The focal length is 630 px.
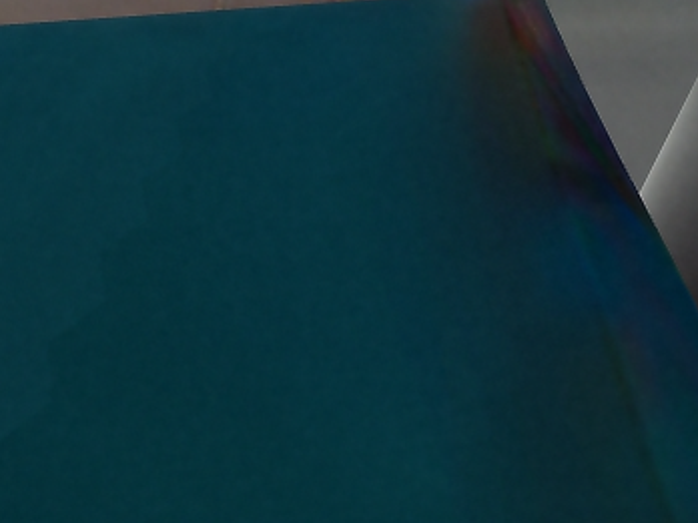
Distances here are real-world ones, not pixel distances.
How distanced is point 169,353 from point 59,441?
0.060ft

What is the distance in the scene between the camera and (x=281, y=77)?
5.53 inches

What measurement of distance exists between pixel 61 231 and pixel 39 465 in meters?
0.04

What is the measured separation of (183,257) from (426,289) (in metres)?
0.04

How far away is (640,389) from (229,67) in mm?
107

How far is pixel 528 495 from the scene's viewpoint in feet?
0.29

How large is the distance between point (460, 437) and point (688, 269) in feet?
0.23

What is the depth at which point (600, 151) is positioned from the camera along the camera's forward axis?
12.8 centimetres

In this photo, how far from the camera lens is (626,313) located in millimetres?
106

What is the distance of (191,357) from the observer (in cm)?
10.2

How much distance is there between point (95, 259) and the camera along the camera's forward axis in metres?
0.11

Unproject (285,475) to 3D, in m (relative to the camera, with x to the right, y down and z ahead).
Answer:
(-0.008, 0.029, 0.092)

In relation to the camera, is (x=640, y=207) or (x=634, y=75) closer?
(x=640, y=207)

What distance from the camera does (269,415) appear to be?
0.317 ft

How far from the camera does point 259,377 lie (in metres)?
0.10

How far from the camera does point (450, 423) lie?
0.10 metres

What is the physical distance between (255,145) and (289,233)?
0.02 m

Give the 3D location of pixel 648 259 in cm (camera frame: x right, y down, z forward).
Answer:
(5.6, -0.1, 11.3)

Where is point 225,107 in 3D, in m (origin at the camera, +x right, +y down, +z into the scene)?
(-0.026, -0.033, 0.134)

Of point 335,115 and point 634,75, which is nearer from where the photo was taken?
point 335,115
